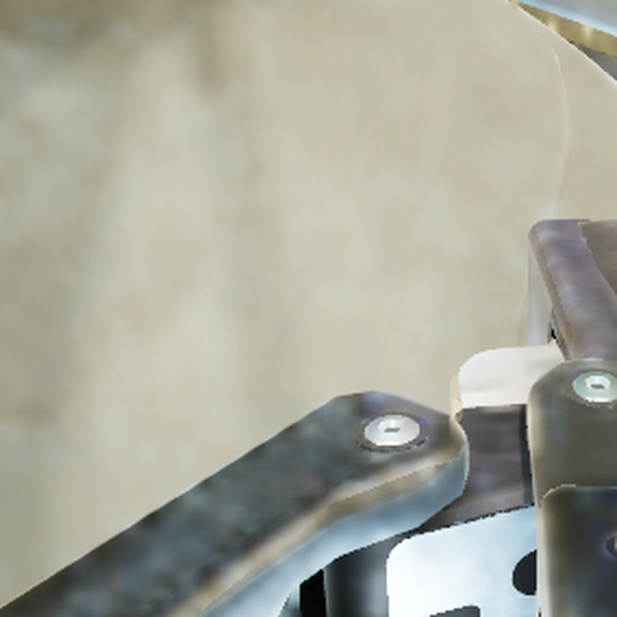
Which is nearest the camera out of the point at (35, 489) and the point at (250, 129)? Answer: the point at (35, 489)
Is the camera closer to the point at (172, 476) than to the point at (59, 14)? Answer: yep
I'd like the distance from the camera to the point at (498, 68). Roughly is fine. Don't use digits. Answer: forty-eight centimetres
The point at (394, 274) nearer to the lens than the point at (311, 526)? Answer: nope
